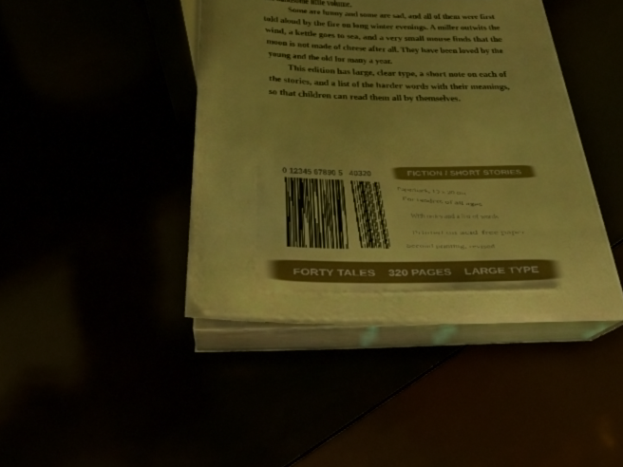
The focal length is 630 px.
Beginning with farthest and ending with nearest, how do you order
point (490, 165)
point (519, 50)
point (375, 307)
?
point (519, 50), point (490, 165), point (375, 307)

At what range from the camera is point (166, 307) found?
203 mm

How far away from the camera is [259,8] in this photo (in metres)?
0.222

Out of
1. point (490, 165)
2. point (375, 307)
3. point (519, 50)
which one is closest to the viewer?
point (375, 307)

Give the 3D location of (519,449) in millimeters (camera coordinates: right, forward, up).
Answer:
(63, 195, -65)

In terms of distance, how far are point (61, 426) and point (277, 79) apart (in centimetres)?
12.8

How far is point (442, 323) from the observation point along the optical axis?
180 millimetres

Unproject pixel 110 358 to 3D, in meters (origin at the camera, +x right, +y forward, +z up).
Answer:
(-0.062, 0.196, -0.039)

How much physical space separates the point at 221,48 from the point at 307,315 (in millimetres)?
96

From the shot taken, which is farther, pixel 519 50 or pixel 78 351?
pixel 519 50

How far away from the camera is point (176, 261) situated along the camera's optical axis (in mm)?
210

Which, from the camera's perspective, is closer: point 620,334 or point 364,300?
point 364,300

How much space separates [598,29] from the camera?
0.260 metres

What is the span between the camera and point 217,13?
0.216 metres

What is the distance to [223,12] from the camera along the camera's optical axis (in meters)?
0.217

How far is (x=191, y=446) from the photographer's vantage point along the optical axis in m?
0.186

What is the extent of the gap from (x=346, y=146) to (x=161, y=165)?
0.225 ft

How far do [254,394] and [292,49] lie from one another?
0.115 meters

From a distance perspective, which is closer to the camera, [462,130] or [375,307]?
[375,307]

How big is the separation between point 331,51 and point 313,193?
5.7cm

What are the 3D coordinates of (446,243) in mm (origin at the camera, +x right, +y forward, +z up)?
(40, 191, -3)

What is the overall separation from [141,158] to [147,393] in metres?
0.084

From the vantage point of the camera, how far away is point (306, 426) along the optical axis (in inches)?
7.48
